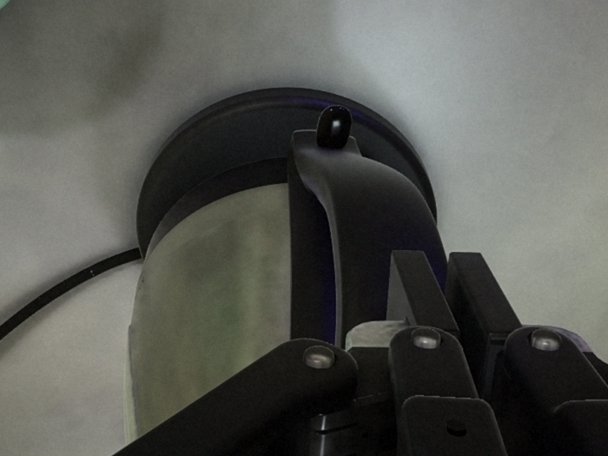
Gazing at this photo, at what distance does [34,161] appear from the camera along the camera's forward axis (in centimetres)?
40.8

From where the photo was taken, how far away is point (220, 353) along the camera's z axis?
0.29 m

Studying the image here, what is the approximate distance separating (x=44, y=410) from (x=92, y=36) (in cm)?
25.8

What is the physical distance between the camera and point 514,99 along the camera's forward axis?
1.295 ft

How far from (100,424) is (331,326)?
0.29 metres

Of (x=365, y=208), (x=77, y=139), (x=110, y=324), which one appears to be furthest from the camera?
(x=110, y=324)

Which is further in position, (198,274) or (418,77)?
(418,77)

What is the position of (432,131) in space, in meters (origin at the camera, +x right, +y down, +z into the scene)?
(0.066, -0.049, 0.404)

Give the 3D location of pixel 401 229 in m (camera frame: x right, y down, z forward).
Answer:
(0.028, 0.001, 0.225)

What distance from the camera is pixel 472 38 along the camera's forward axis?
377 mm

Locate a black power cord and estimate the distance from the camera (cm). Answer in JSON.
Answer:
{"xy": [64, 287], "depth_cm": 44.4}

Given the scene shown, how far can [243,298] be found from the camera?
0.30 metres

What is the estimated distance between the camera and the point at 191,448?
0.10m

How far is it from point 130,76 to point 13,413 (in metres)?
0.25

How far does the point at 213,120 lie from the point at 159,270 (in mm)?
81

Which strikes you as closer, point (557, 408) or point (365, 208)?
point (557, 408)

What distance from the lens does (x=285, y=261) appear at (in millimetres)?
308

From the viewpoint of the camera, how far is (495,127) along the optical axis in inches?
15.87
